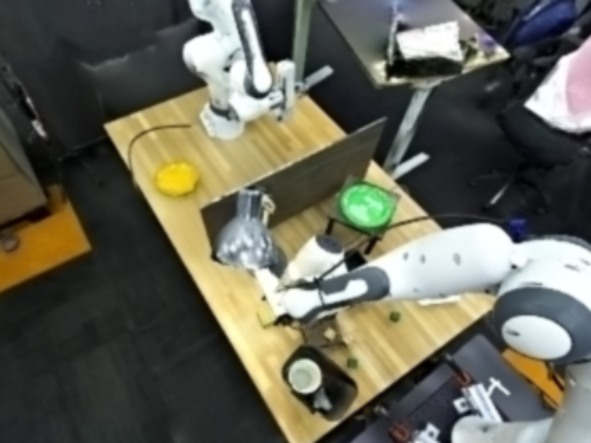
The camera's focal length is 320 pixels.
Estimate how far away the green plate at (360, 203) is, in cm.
110.4
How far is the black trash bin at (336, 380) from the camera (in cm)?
88.5
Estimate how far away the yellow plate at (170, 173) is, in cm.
130.2
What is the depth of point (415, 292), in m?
0.543
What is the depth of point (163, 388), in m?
1.652
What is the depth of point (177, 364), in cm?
170.4
